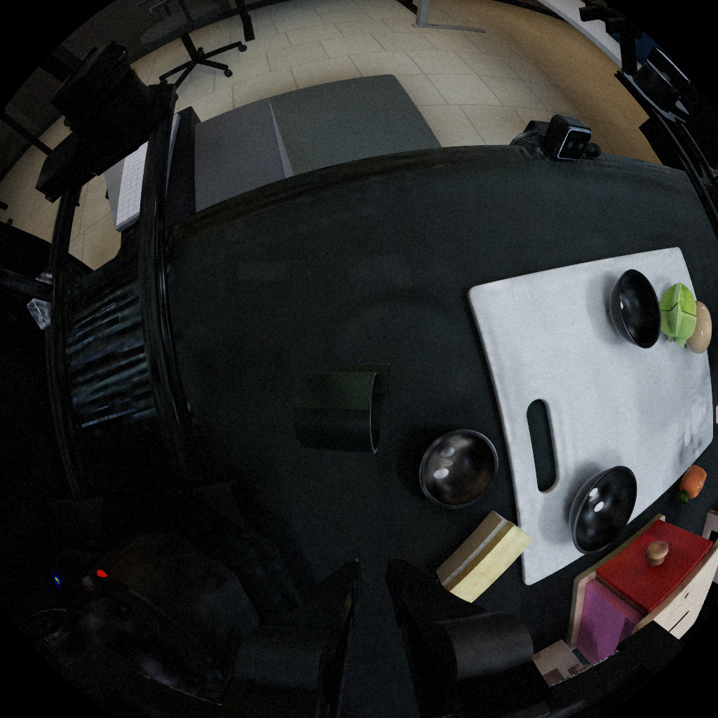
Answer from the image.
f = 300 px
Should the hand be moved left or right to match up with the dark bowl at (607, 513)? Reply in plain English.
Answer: With respect to the fingers, the dark bowl at (607, 513) is located on the right.
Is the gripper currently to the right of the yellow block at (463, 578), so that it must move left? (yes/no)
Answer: No
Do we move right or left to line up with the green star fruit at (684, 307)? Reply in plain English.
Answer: For alignment with the green star fruit at (684, 307), the direction of travel is right.
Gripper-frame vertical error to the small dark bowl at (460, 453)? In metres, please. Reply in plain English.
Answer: The TCP, moving up or down in the gripper's frame to center on the small dark bowl at (460, 453), needs to go 0.030 m up.
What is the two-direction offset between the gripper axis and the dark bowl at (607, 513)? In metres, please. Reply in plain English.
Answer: To line the gripper up with the dark bowl at (607, 513) in its own frame, it should move 0.225 m right and 0.045 m down.
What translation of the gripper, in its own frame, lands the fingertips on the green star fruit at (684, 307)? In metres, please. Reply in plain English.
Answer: In the gripper's frame, the offset from the fingertips to the green star fruit at (684, 307) is 0.328 m right, 0.150 m up and 0.050 m forward.
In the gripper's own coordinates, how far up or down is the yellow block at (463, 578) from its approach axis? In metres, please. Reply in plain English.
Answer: The gripper's vertical error to the yellow block at (463, 578), expressed in its own frame, is 0.062 m down.
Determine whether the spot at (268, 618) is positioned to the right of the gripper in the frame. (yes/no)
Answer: No
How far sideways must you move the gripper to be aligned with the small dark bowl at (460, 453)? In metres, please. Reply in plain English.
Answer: Centering the tool tip on the small dark bowl at (460, 453) calls for a sideways translation of 0.068 m right.
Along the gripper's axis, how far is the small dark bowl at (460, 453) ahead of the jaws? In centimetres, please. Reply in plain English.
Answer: In the pointing direction, the distance still to close between the jaws and the small dark bowl at (460, 453) is 9.3 cm.
